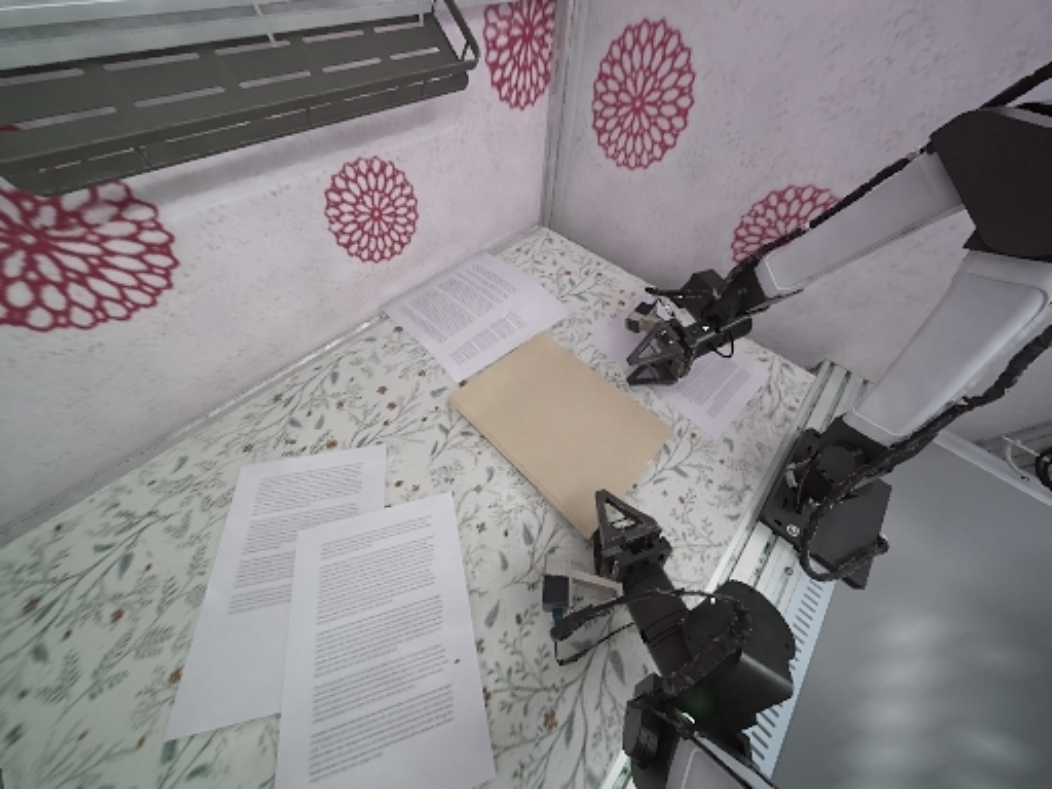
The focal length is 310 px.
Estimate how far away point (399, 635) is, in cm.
37.3
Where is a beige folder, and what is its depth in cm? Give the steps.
Pixel: (529, 407)
Edges: (500, 359), (630, 484)
Apparent size = √((630 − 500)² + (484 − 359)²) = 180 px
Actual size ≈ 30.9 cm
Depth = focal length × actual size / apparent size = 310 × 30.9 / 180 = 53.2 cm
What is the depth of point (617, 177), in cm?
69.7
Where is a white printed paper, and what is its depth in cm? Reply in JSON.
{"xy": [477, 284], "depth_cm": 70.9}
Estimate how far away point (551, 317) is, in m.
0.664
